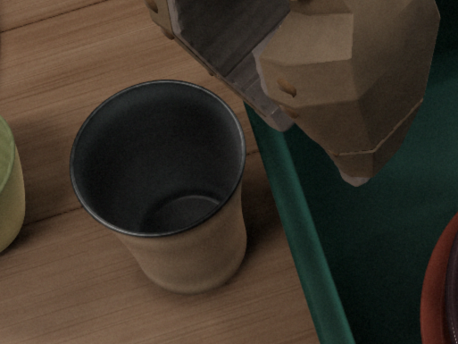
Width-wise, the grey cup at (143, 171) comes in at 74 millimetres.
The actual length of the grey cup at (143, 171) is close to 106 millimetres.
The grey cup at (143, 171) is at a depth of 411 millimetres.
